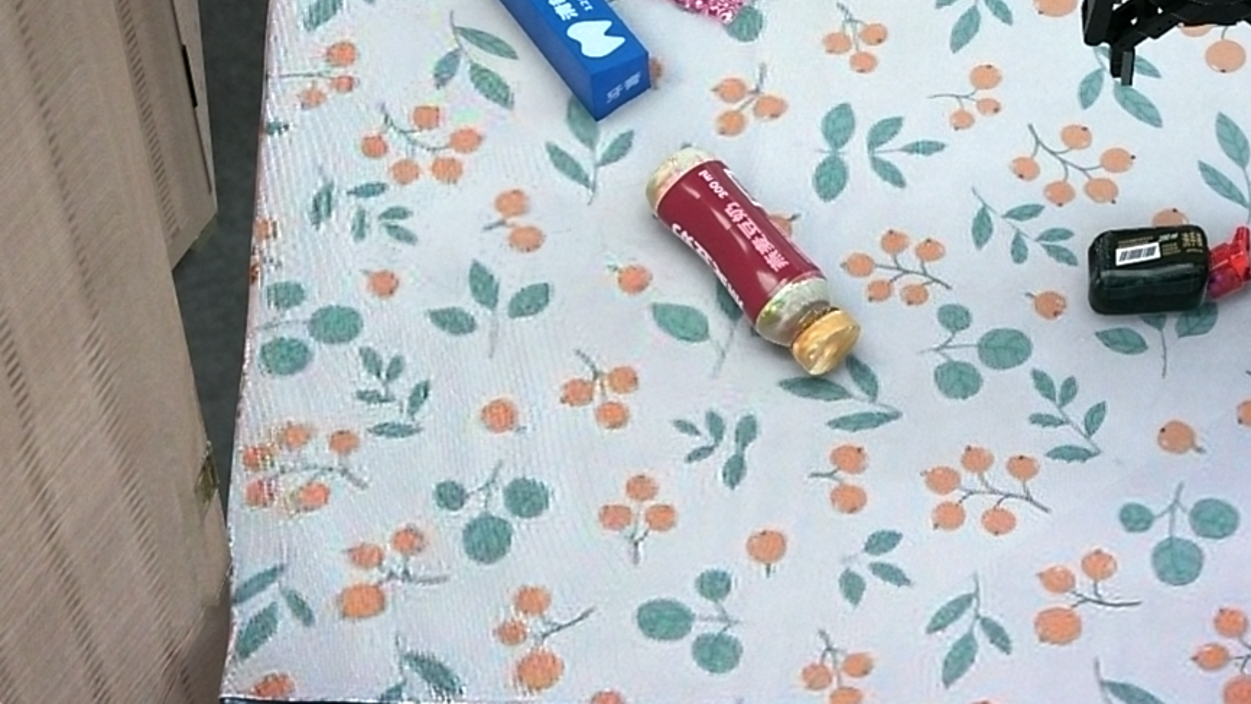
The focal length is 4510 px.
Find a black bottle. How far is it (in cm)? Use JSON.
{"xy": [1117, 276], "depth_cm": 294.2}
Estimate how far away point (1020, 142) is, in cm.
304.3
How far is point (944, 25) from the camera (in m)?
3.10
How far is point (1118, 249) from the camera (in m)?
2.95
